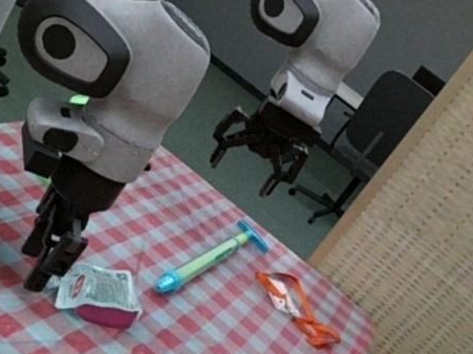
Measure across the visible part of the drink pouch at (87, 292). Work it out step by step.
Actual size ≈ 11.0 cm
Edges: (49, 285), (139, 303)
Size in pixels = √((139 − 49)² + (303 − 285)²) = 92 px
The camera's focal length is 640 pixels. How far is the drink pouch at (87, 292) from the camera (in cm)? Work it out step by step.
Depth = focal length × actual size ÷ size in pixels = 640 × 11.0 ÷ 92 = 76.5 cm
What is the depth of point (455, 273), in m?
1.29
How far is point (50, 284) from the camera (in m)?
0.76
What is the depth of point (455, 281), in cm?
129.0
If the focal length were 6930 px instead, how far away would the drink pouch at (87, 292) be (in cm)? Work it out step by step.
Depth = focal length × actual size ÷ size in pixels = 6930 × 11.0 ÷ 92 = 828.6 cm
